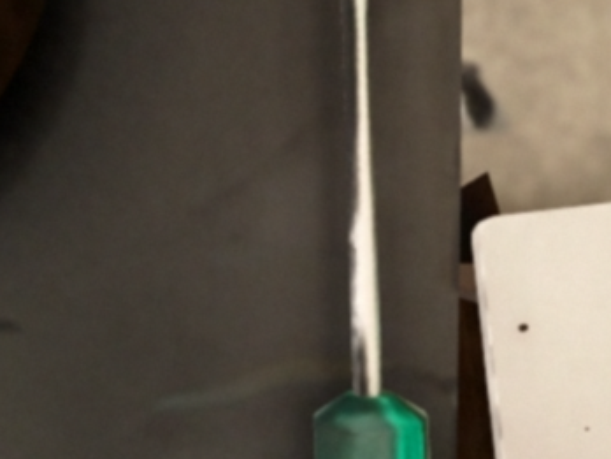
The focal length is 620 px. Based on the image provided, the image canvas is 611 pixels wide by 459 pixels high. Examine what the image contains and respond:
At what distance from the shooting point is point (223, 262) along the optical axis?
0.13m

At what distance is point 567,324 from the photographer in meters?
0.32

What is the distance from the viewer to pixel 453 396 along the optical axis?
0.13 meters

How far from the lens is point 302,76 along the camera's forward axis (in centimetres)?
13.2

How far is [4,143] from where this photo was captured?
13.4cm

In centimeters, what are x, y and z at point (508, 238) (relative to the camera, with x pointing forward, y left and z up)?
(32.4, -10.9, -0.5)

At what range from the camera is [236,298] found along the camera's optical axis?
0.13 m

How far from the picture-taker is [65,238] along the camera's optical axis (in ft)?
0.43

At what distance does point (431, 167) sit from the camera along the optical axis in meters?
0.13

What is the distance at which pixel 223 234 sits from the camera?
0.13m
